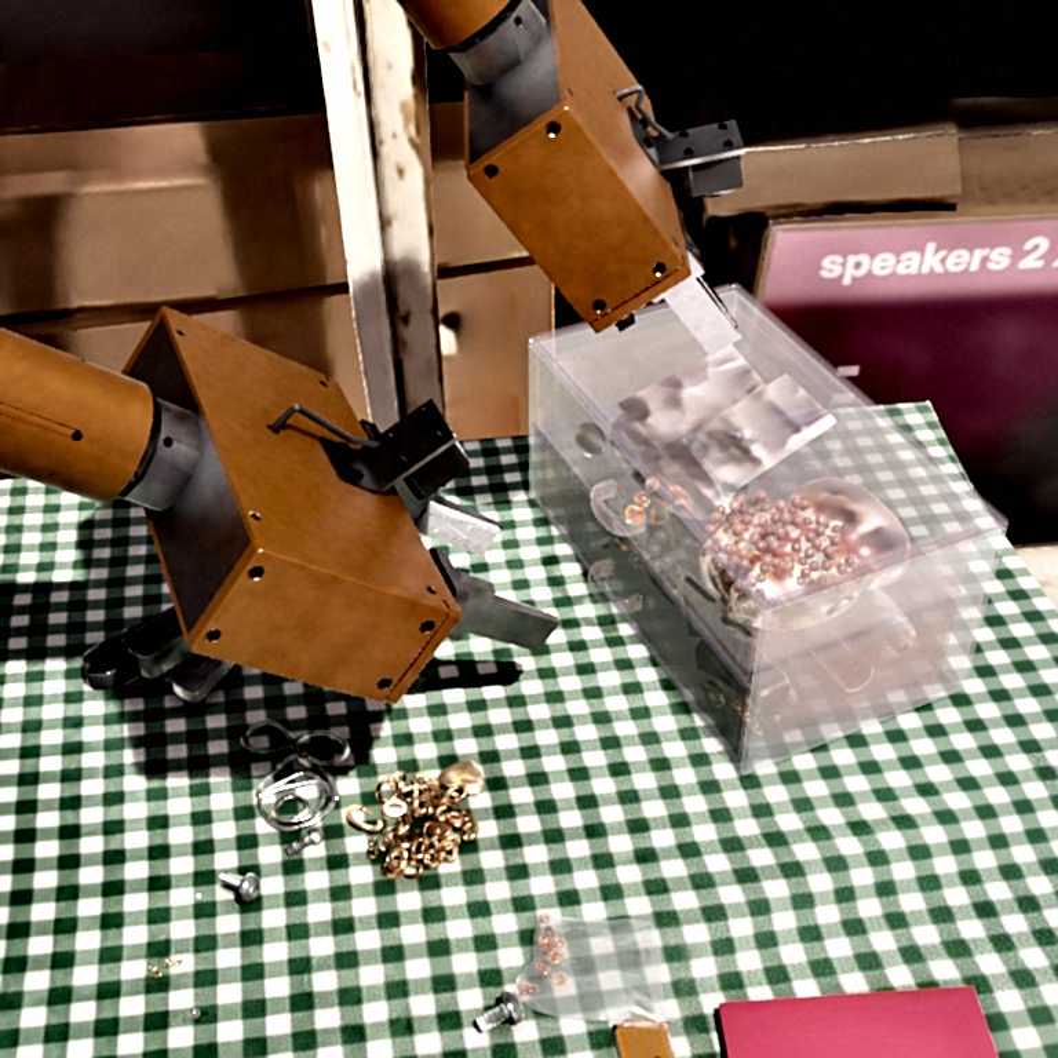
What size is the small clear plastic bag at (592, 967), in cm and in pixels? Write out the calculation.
Actual size: about 4.7 cm
Edges: (529, 961), (661, 975)
Size in pixels = sqrt((661 - 529)^2 + (975 - 961)^2) = 133 px
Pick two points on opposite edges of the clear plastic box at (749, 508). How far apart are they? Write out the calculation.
Actual size: about 14.1 cm
Edges: (621, 616), (877, 403)
Size in pixels = sqrt((877 - 621)^2 + (616 - 403)^2) = 333 px
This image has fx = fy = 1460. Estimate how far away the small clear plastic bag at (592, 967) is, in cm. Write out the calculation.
Depth = focal length * actual size / size in pixels = 1460 * 4.7 / 133 = 51.6 cm
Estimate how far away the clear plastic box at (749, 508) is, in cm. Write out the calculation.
Depth = focal length * actual size / size in pixels = 1460 * 14.1 / 333 = 61.8 cm
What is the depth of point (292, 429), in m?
0.537
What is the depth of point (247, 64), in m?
1.152
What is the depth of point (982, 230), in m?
1.093
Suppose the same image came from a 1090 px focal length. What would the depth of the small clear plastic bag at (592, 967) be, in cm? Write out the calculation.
Depth = focal length * actual size / size in pixels = 1090 * 4.7 / 133 = 38.5 cm
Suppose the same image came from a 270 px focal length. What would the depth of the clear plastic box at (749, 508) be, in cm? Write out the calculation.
Depth = focal length * actual size / size in pixels = 270 * 14.1 / 333 = 11.4 cm
